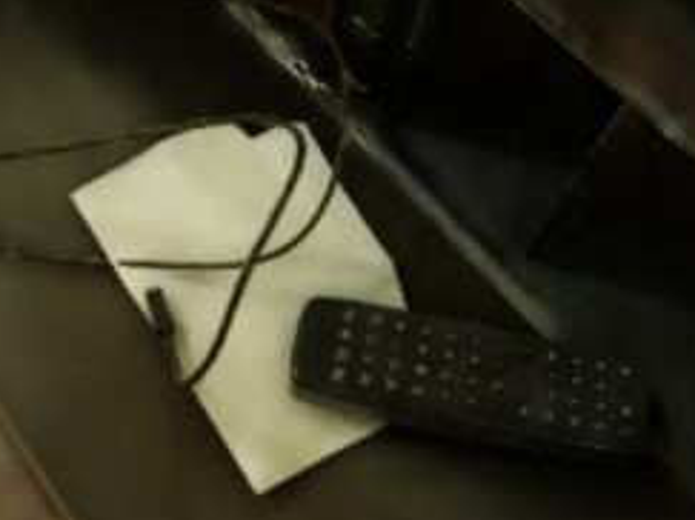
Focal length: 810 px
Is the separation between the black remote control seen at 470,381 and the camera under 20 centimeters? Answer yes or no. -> no
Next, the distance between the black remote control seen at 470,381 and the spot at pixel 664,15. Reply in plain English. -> Just about 17.6 centimeters.
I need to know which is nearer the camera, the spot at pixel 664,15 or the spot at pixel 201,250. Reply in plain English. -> the spot at pixel 664,15
